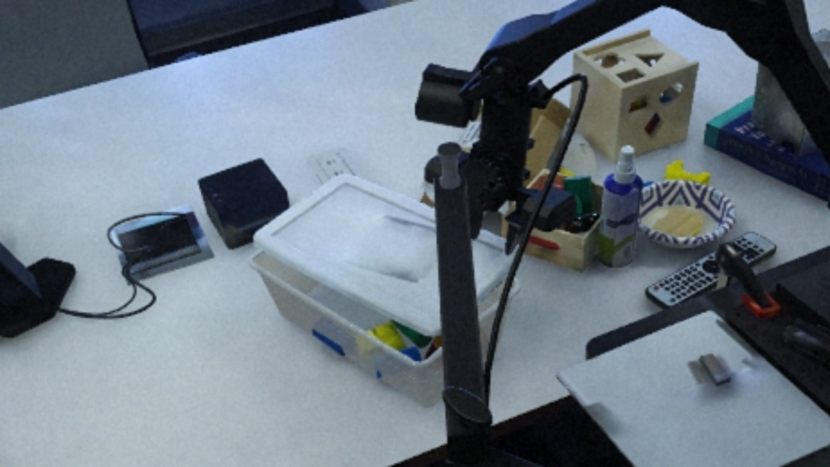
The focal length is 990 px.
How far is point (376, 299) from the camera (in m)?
1.277
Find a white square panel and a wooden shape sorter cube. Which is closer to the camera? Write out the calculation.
White square panel: at (724, 422), depth ≈ 103.0 cm
Wooden shape sorter cube: at (611, 83), depth ≈ 154.8 cm
Compare the depths: 103.0 < 154.8
Answer: white square panel
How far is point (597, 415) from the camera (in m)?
1.060
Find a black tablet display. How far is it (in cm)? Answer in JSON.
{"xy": [15, 306], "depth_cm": 152.3}
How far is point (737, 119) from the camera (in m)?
1.595
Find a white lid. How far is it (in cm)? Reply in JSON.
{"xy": [331, 229], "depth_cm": 140.6}
